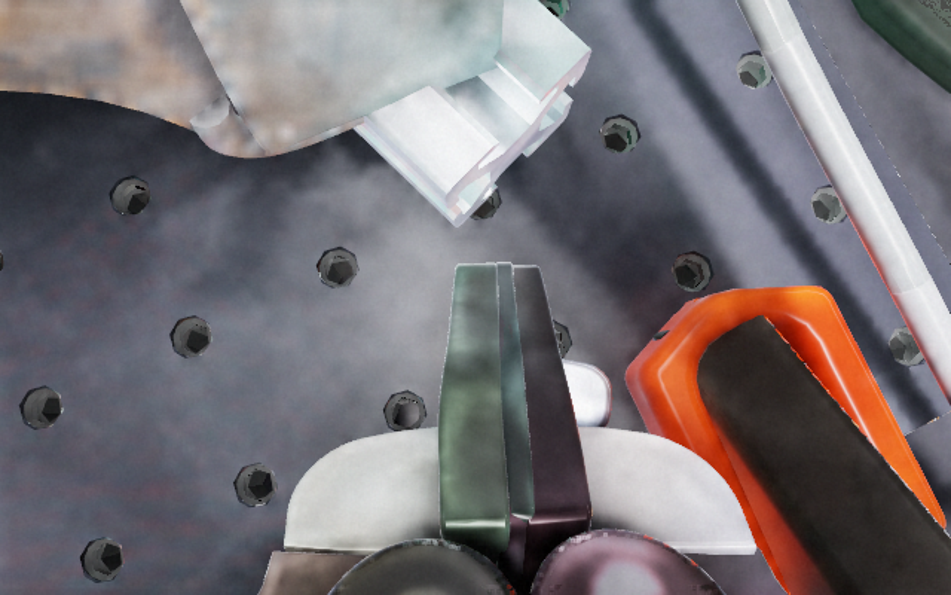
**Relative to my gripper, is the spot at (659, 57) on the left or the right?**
Right

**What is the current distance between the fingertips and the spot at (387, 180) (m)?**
0.033 meters

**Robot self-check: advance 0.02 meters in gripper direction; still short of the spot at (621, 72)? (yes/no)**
Yes

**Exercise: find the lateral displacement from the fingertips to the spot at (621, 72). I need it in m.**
Right 0.021 meters

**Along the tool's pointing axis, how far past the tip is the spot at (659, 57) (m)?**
0.039 meters

